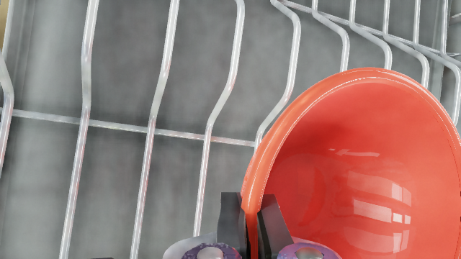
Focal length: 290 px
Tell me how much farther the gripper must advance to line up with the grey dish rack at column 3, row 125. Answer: 1.1 in.
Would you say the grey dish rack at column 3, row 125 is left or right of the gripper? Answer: Left.
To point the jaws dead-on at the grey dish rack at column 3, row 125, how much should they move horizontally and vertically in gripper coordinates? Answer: 4.0 in to the left, 1.2 in up.
